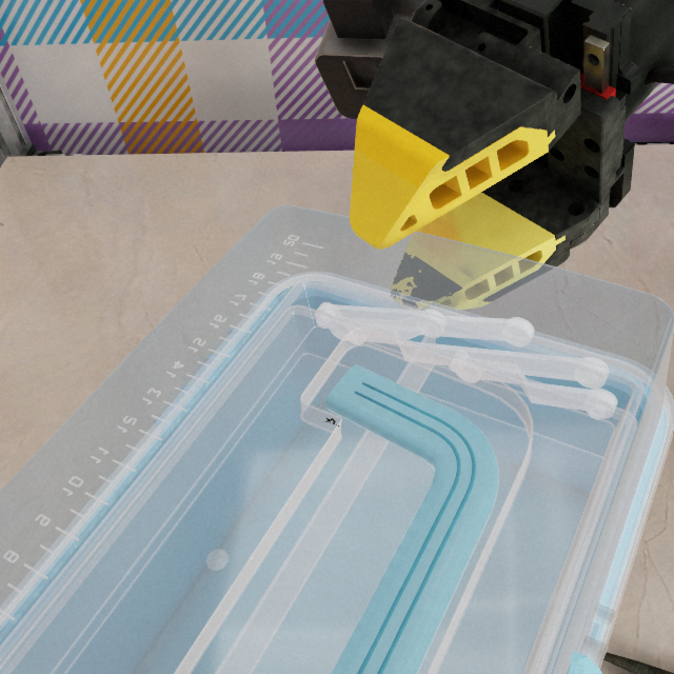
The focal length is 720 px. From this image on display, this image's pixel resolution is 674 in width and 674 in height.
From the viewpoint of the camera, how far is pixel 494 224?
28.1 centimetres

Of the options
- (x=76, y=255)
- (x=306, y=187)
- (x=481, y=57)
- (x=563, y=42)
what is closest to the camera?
(x=481, y=57)

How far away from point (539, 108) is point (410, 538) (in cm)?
12.6

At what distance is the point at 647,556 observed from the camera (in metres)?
0.392

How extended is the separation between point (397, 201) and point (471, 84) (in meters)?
0.040

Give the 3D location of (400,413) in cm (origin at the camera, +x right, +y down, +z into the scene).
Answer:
(1.7, 2.0, 18.7)

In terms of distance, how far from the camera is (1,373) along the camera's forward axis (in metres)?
0.517

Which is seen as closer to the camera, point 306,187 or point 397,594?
point 397,594

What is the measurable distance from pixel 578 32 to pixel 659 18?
3.6 centimetres

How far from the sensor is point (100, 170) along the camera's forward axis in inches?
27.14

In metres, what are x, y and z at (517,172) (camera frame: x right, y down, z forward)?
(0.073, -0.066, 0.288)

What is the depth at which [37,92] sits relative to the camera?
75.1 centimetres

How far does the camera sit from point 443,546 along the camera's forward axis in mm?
161

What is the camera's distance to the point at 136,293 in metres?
0.566

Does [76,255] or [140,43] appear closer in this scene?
[76,255]

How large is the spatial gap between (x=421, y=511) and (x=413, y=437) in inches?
0.82

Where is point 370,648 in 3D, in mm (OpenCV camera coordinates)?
(7, 64, 148)

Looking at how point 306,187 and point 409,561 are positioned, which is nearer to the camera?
point 409,561

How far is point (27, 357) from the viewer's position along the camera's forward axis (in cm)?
52.6

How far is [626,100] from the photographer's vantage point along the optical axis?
24.6 centimetres

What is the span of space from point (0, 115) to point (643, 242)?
622 millimetres

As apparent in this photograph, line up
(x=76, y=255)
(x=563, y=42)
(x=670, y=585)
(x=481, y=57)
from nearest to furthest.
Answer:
1. (x=481, y=57)
2. (x=563, y=42)
3. (x=670, y=585)
4. (x=76, y=255)

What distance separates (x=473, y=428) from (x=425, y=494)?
22 mm
